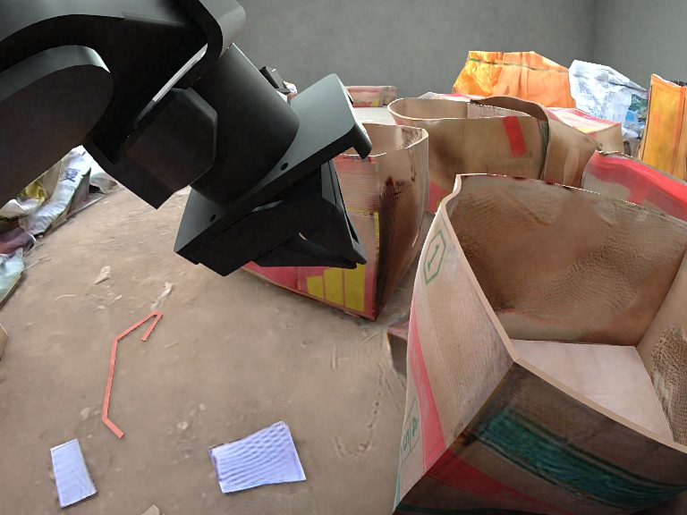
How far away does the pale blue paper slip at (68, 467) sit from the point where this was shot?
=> 23.6 cm
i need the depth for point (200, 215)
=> 13.4 cm
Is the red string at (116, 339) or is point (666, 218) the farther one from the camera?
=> the red string at (116, 339)
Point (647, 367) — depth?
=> 33.6 cm
